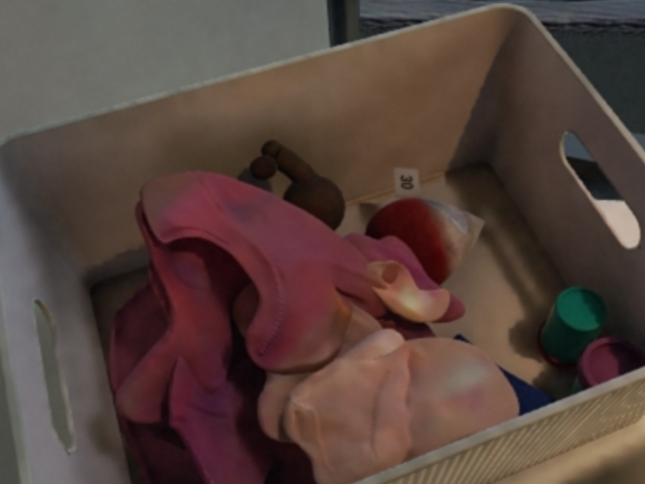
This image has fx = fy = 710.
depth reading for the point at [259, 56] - 1380 mm
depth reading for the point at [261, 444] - 430 mm
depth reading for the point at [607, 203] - 610 mm
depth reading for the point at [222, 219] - 437 mm
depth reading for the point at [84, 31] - 852 mm
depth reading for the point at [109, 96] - 926 mm
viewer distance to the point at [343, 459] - 361 mm
